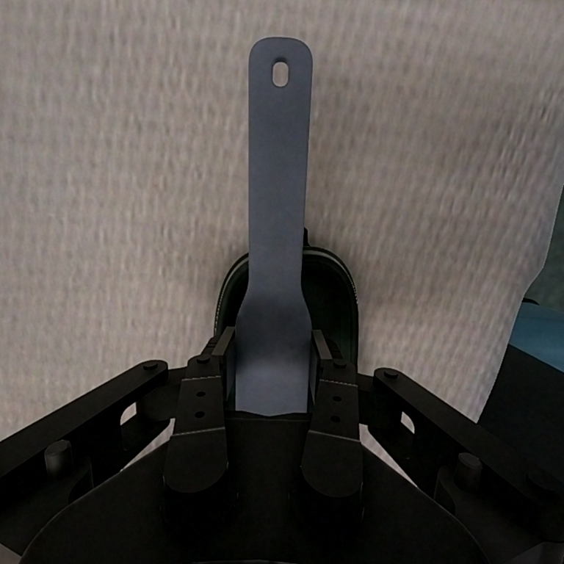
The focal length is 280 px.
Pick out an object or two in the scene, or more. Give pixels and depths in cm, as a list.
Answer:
- gray spatula (279,310): 13.6 cm

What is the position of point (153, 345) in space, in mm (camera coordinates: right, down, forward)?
(-89, 44, 195)

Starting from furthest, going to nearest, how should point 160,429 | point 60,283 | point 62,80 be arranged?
point 60,283
point 62,80
point 160,429

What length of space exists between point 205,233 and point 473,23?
0.195 meters

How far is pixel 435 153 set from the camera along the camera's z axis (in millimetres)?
172

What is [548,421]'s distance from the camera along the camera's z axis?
10.34 inches

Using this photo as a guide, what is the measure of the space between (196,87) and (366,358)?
0.203 m

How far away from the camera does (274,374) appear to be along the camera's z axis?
143 millimetres

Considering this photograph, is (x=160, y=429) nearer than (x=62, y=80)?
Yes

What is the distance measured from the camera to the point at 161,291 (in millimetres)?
187

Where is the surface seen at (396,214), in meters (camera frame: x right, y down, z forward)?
(0.073, -0.043, 0.179)

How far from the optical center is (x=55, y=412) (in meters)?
0.078

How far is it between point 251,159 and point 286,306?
6.7 centimetres

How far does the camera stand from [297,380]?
0.143 meters

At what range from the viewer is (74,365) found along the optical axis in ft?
0.645

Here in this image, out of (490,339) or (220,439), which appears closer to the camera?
(220,439)

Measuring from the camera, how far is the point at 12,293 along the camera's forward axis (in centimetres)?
18.5

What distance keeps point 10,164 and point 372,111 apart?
0.721ft
